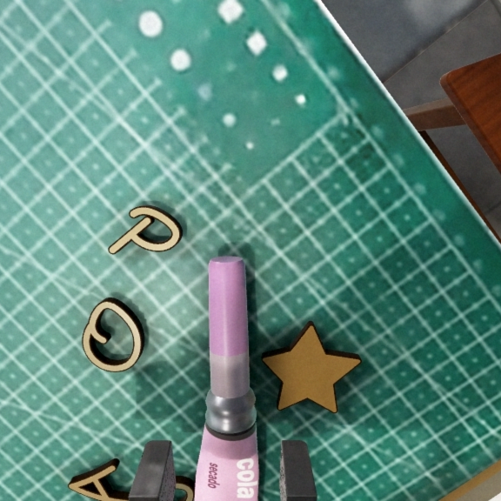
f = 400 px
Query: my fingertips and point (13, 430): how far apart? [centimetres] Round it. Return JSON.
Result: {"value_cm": 8}
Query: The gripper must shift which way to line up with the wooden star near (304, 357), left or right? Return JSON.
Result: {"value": "right"}
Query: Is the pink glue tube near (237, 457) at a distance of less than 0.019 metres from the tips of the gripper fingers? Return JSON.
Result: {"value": true}
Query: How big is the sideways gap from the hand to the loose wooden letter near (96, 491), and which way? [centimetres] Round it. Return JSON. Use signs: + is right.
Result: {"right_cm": -5}
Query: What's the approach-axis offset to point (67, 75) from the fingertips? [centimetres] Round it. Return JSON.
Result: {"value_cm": 4}
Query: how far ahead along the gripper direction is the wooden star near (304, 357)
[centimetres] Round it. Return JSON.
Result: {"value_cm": 2}
